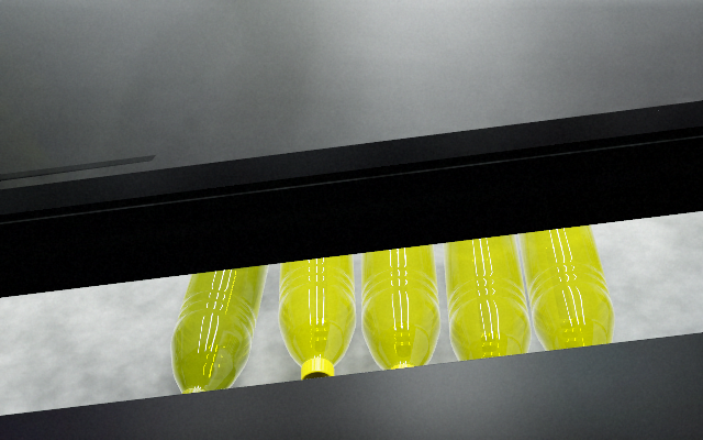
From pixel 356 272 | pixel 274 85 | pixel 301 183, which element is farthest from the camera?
pixel 356 272

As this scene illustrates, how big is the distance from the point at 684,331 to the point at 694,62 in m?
0.729

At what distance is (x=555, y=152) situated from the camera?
1.496ft

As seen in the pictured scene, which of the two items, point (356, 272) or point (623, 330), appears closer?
point (623, 330)

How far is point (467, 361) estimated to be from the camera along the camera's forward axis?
3.250ft

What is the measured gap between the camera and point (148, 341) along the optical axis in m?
1.211

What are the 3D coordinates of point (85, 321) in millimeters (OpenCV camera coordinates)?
(-303, 116, 1250)

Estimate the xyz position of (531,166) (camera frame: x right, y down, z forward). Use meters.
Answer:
(0.076, -0.022, 0.462)

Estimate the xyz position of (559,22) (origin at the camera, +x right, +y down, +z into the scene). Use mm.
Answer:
(97, -91, 509)

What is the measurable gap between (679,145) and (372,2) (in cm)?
17.3

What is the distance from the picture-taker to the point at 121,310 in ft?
4.134

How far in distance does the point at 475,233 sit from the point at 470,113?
0.185ft

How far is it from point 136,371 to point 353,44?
0.740 meters

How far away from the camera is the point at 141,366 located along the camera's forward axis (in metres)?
1.178

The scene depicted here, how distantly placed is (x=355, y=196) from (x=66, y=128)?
130 mm

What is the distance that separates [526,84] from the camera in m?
0.466

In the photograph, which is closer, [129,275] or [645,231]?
[129,275]

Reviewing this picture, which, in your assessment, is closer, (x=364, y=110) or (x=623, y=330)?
(x=364, y=110)

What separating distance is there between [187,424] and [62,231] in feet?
1.719

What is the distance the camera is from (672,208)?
0.476 meters

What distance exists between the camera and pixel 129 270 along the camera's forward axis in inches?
18.77

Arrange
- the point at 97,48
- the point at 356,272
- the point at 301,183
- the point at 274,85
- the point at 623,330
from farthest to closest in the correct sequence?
1. the point at 356,272
2. the point at 623,330
3. the point at 97,48
4. the point at 274,85
5. the point at 301,183

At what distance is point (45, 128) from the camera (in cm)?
48.0
